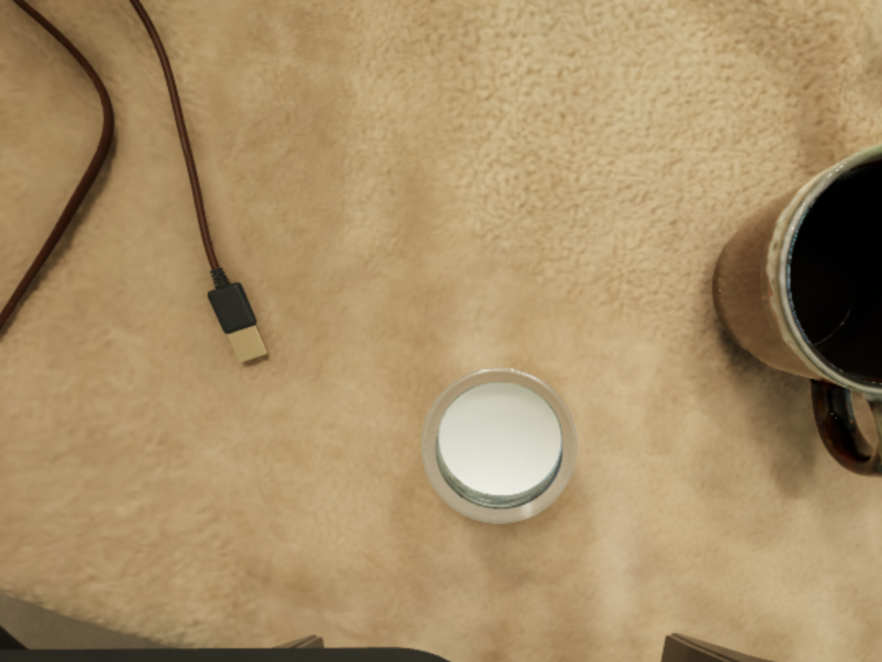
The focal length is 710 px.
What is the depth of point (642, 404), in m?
0.295
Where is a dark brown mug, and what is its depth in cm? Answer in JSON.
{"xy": [859, 311], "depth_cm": 28.2}
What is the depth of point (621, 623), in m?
0.302
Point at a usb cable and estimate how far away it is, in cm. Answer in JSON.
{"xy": [242, 324], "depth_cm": 28.1}
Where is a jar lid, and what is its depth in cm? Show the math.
Position in the image: (497, 423)
Edge pixels: (499, 381), (499, 508)
Span in pixels = 508 - 381 = 127 px
Actual span: about 4.3 cm
Distance = focal length * actual span / span in pixels = 710 * 4.3 / 127 = 24.0 cm
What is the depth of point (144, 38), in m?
0.274
